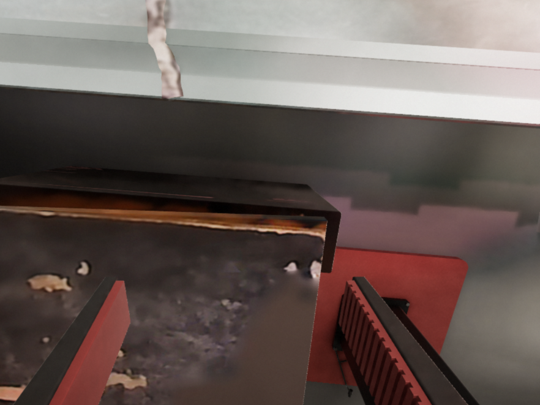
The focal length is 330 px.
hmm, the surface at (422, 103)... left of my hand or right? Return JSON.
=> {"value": "right"}
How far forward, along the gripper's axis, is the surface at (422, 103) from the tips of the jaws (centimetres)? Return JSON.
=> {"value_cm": 14.4}
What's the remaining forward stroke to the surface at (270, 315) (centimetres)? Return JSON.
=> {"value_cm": 30.5}
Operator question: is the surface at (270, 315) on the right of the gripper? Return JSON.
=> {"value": true}
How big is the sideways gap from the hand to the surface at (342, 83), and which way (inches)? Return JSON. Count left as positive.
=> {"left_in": -3.3}
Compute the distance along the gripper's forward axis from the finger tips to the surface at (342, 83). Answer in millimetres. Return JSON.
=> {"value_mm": 152}
